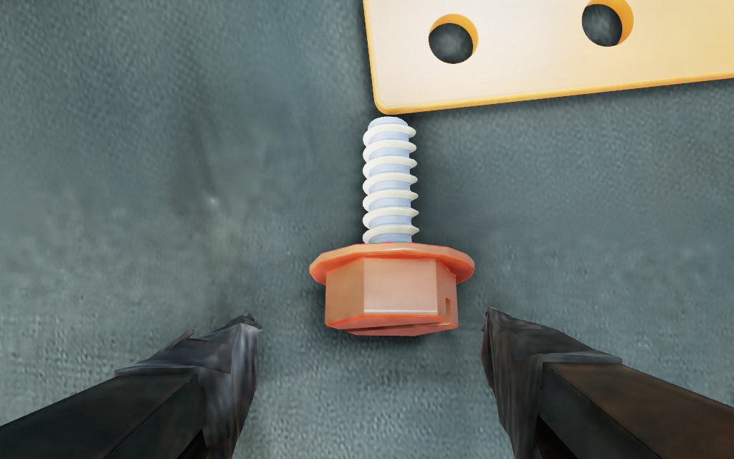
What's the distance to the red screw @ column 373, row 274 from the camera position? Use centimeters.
9.7 cm
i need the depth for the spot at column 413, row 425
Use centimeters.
12.7 cm
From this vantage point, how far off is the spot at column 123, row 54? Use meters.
0.125 m
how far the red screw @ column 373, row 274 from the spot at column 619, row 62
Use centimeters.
7.7 cm
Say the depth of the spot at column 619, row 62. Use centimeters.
11.9 cm
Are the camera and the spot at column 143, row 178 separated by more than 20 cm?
No
